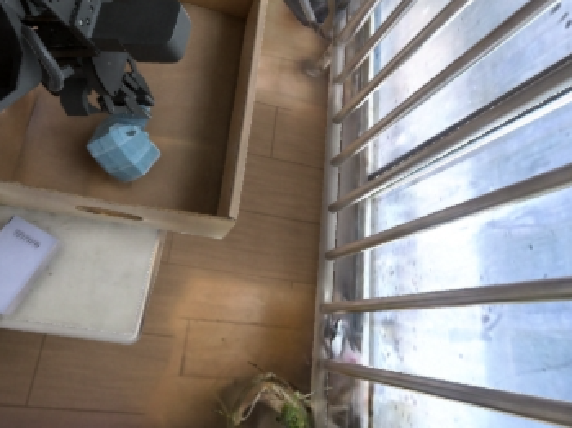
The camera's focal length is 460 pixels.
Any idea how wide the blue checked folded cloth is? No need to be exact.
About 0.09 metres across.
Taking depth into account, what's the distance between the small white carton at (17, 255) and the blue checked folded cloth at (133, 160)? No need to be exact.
My estimate is 0.16 metres.
